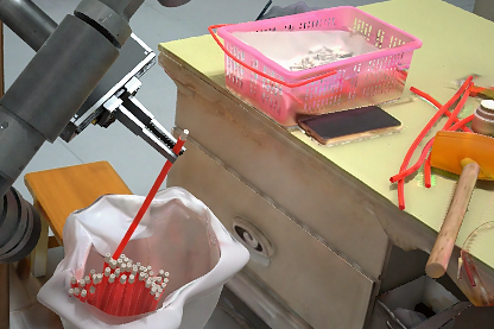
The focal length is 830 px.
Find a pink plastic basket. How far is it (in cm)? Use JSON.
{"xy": [247, 61], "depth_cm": 140.1}
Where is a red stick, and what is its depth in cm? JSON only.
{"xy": [168, 165], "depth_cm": 103.6}
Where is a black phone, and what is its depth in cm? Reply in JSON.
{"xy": [352, 122], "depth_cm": 138.5}
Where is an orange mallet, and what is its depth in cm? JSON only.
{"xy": [480, 149], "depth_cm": 124.5}
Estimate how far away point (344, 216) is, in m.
1.350
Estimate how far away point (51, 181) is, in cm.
162.1
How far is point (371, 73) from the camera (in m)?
1.436
